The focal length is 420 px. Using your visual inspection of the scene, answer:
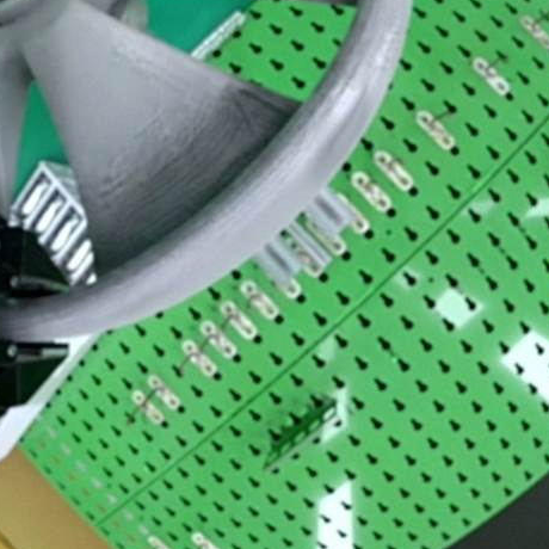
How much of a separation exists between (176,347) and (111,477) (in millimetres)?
347

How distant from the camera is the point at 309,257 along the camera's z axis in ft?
2.19

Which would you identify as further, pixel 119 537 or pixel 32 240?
pixel 119 537

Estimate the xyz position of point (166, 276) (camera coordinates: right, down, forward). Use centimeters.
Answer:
(-2.9, 0.0, 11.1)

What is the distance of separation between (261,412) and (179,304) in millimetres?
235

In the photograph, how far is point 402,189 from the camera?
0.64 meters

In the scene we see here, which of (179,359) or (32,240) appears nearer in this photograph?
(32,240)

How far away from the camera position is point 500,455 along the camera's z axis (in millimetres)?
644

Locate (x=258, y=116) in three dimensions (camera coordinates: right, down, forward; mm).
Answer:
(-5, -54, 138)

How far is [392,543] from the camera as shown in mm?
688

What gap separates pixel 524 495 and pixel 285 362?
62.1 centimetres

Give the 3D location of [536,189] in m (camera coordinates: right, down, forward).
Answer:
(0.435, -0.150, 0.604)

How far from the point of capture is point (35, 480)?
35.40 inches

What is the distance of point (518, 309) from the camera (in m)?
0.62

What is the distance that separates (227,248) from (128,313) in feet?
0.12

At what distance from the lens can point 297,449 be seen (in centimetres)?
63.3

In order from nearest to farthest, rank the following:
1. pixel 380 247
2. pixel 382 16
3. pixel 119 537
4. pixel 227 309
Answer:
pixel 382 16 → pixel 380 247 → pixel 227 309 → pixel 119 537

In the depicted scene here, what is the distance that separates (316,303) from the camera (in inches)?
26.58

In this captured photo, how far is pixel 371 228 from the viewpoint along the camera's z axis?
652mm

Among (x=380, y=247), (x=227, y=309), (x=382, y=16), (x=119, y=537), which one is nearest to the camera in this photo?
(x=382, y=16)

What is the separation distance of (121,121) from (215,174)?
0.04m

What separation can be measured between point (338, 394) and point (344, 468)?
0.475 feet

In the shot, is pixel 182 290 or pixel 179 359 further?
pixel 179 359
